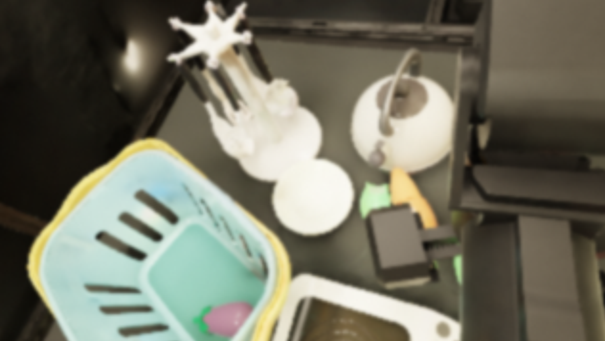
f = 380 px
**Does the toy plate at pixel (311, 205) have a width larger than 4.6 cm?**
Yep

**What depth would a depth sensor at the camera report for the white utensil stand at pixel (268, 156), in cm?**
Approx. 52.0 cm

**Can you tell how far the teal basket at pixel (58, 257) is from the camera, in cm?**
Approx. 40.6 cm

